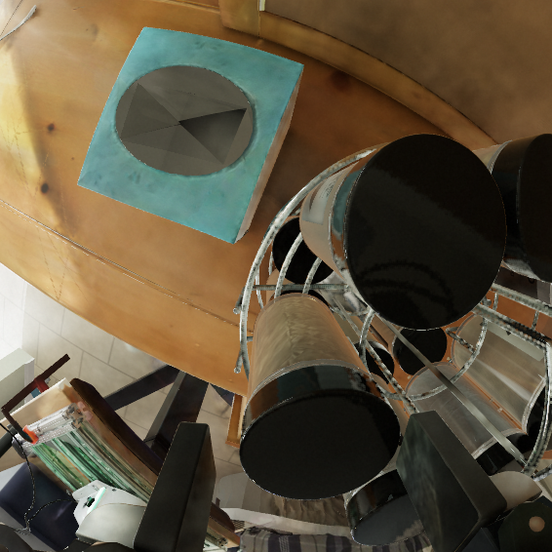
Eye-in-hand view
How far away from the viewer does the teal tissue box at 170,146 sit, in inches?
6
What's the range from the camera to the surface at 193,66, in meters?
0.14
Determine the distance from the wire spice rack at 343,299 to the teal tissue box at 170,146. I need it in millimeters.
218
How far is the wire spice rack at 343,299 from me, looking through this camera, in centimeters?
30
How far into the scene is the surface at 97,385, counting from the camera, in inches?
51
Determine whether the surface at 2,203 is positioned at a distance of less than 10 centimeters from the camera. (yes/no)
No.
